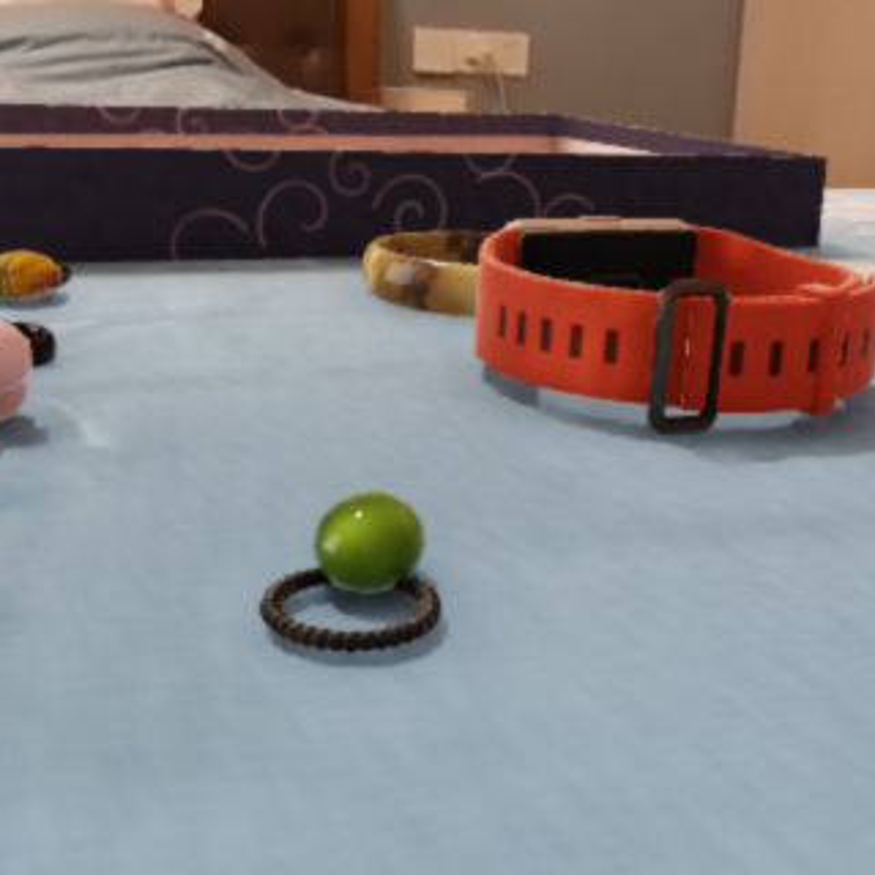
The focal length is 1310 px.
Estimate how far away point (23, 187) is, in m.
0.33
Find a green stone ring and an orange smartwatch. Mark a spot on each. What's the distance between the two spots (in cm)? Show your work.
Green stone ring: at (373, 529), depth ≈ 14.3 cm
Orange smartwatch: at (622, 324), depth ≈ 21.7 cm
Difference in the image plane ≈ 4.4 cm
Depth difference = 21.7 - 14.3 = 7.4 cm
Total distance = sqrt(difference in the image plane^2 + depth difference^2) = sqrt(4.4^2 + 7.4^2) = 8.6 cm
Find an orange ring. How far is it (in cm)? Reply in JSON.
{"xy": [25, 280], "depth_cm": 28.4}
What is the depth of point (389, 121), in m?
0.57
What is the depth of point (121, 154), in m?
0.34
